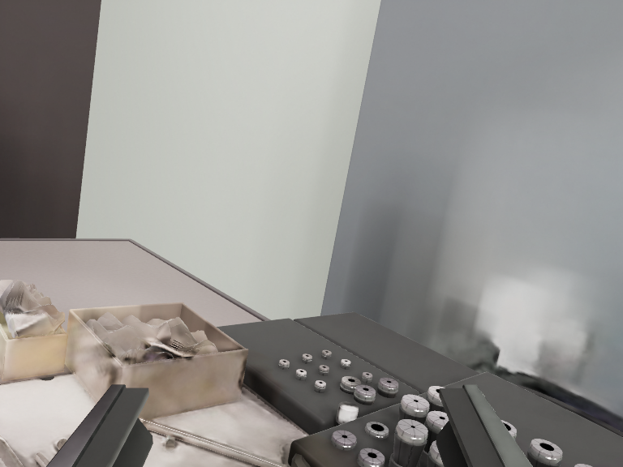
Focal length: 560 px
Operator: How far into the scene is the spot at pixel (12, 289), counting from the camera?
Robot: approximately 26.3 in
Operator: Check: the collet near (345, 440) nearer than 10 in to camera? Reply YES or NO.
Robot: NO
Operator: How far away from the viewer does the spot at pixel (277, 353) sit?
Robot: approximately 29.8 in
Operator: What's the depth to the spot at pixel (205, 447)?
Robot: approximately 22.0 in
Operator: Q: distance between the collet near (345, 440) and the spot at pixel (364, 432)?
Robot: approximately 1.6 in
